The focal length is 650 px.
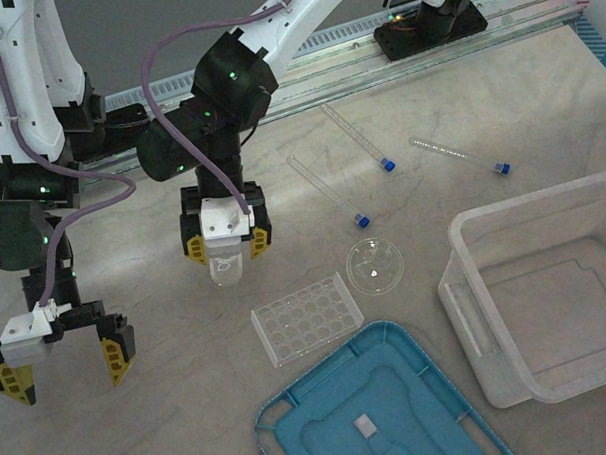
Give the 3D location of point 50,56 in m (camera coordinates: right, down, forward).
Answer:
(-0.291, -0.196, 0.750)

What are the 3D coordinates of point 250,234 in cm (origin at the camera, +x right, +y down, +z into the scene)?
(-6.1, 0.8, 75.7)

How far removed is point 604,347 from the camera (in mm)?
906

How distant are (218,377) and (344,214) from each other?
302 mm

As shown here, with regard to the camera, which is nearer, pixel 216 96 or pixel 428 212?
pixel 216 96

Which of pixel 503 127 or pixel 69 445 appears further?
pixel 503 127

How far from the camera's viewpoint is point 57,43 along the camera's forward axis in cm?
75.0

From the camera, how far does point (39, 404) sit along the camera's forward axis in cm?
81.2

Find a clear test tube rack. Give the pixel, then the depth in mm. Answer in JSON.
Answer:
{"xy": [329, 325], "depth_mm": 860}

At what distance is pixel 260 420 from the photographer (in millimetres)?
825

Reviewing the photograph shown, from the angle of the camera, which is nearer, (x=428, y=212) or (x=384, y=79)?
(x=428, y=212)

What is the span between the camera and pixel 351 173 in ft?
3.304

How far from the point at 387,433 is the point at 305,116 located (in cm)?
50.3

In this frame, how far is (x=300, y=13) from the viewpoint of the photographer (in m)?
0.708

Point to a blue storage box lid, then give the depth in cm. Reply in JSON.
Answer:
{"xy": [373, 410], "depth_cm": 83.9}

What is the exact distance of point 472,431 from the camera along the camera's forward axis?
840mm

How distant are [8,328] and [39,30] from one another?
32.3 cm

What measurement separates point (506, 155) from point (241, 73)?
52.5 cm

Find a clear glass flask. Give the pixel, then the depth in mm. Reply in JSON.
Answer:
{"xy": [378, 265], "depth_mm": 863}

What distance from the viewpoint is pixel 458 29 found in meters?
1.132
